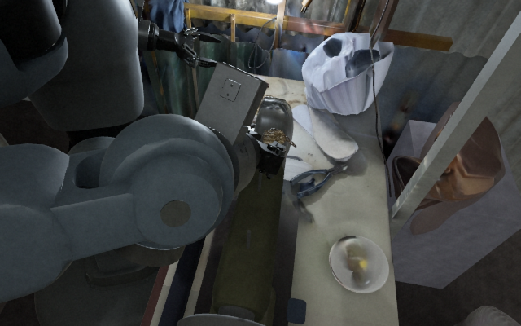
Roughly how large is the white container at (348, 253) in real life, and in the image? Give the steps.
Real span ≈ 11.2 cm
Edges: (329, 264), (388, 264)
Span in the image = 388 − 329 = 59 px
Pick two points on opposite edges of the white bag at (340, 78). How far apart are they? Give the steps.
Real span ≈ 21.6 cm
Edges: (330, 112), (356, 33)
Span in the image = √((356 − 330)² + (112 − 33)²) = 83 px
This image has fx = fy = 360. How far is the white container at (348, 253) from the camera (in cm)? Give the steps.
Depth = focal length × real span ÷ span in the image = 360 × 11.2 ÷ 59 = 68.3 cm
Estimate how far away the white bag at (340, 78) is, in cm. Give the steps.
Depth = focal length × real span ÷ span in the image = 360 × 21.6 ÷ 83 = 93.7 cm
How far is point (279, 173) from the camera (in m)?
0.616
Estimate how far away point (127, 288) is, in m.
1.147
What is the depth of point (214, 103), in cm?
30.2
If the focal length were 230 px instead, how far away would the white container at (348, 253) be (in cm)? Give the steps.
Depth = focal length × real span ÷ span in the image = 230 × 11.2 ÷ 59 = 43.7 cm
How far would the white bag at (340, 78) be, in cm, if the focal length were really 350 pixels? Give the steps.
Depth = focal length × real span ÷ span in the image = 350 × 21.6 ÷ 83 = 91.1 cm
